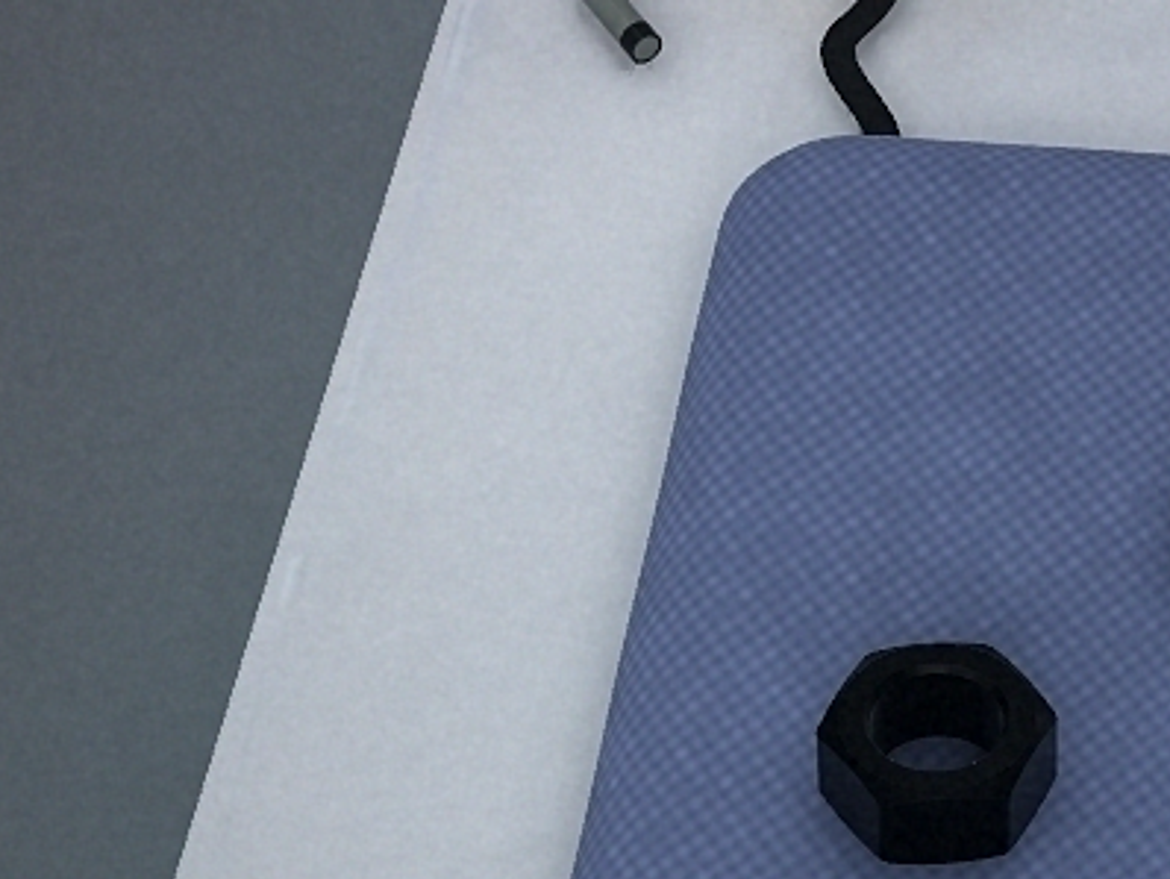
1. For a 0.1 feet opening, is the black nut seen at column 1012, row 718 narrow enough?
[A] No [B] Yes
A
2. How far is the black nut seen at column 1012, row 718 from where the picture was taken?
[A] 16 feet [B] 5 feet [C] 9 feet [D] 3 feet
B
